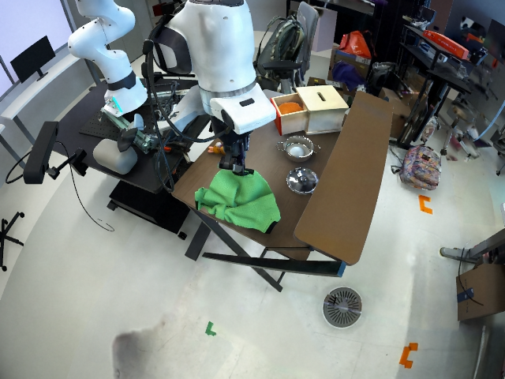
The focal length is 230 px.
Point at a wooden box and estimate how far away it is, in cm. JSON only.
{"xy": [316, 118], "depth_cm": 71.8}
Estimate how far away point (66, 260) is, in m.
1.23
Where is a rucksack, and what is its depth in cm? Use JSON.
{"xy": [278, 43], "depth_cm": 121.3}
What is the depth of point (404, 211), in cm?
134.8
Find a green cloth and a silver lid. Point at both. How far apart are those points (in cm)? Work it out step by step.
Green cloth: at (240, 200), depth ≈ 52.4 cm
Silver lid: at (298, 178), depth ≈ 66.2 cm
Difference across the image ≈ 17.5 cm
Depth difference = 66.2 − 52.4 = 13.8 cm
Distance = √(difference across the image² + depth difference²) = √(17.5² + 13.8²) = 22.3 cm
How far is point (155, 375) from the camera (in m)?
0.86
